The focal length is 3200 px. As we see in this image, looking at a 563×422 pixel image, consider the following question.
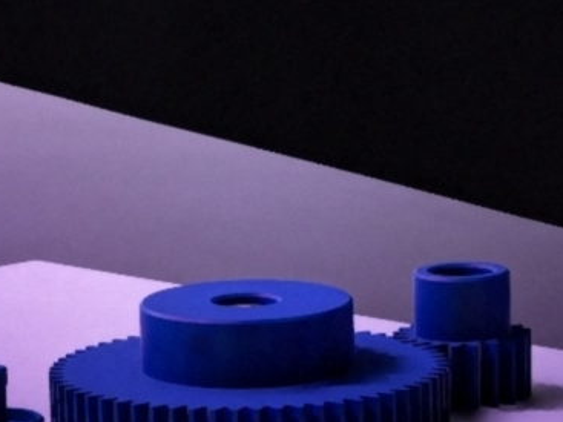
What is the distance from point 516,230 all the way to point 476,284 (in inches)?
8.09

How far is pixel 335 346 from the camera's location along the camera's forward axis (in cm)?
48.9

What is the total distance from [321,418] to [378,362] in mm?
30

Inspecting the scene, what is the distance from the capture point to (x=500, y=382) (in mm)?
512

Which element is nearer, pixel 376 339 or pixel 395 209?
pixel 376 339

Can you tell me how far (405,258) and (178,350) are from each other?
0.20m

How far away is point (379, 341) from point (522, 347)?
23 millimetres

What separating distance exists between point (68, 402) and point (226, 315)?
0.090ft

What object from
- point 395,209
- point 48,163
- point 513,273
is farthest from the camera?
point 48,163

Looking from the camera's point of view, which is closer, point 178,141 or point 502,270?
point 502,270

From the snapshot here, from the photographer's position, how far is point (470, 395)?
510 mm

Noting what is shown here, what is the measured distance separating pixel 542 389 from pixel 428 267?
2.8 centimetres

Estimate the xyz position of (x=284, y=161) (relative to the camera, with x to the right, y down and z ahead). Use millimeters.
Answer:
(1, -13, 827)

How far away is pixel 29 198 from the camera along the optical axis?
77.6cm

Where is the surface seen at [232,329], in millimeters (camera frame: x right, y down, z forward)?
(-7, 18, 482)

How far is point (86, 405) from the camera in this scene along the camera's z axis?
480mm

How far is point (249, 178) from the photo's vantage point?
799 mm

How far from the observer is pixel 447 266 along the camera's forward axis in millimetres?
521

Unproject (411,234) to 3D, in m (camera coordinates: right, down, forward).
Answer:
(0.029, 0.005, 0.713)

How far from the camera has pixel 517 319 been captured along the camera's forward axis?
24.16 inches

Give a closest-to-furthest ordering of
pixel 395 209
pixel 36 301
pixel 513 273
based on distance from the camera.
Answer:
pixel 36 301 → pixel 513 273 → pixel 395 209

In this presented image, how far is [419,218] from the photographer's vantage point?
733 millimetres
